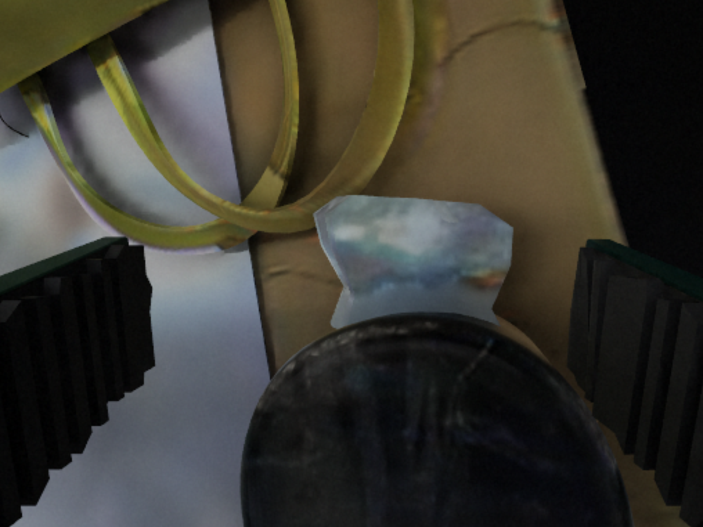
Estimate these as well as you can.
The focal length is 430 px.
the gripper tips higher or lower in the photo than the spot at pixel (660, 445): higher
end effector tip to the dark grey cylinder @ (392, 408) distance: 5 centimeters
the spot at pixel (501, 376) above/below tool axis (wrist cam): 3 centimeters down
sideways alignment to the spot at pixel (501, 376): 3 centimeters right
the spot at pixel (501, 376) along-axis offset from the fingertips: 2 centimeters
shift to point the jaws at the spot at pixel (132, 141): 12 centimeters left, 2 centimeters up
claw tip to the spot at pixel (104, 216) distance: 17 centimeters
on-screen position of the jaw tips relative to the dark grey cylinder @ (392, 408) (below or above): above
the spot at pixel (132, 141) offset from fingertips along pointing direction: 15 centimeters
